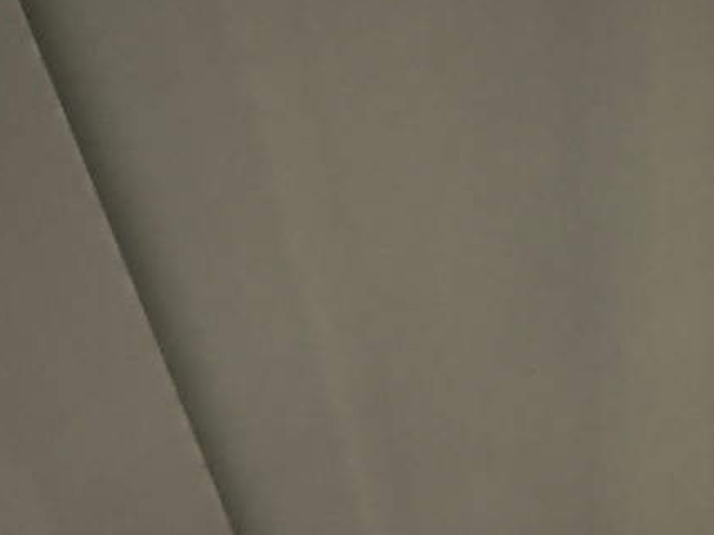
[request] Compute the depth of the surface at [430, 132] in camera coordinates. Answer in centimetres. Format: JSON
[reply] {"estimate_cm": 48}
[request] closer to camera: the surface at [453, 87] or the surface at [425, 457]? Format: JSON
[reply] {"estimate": "surface at [453, 87]"}
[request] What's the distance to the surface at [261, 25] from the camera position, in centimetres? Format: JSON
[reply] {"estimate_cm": 42}
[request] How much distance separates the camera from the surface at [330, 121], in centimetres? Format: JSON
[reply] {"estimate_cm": 45}
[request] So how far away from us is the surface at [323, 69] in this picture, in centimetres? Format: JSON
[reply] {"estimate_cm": 44}
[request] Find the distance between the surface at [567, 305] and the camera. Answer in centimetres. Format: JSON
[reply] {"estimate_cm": 58}
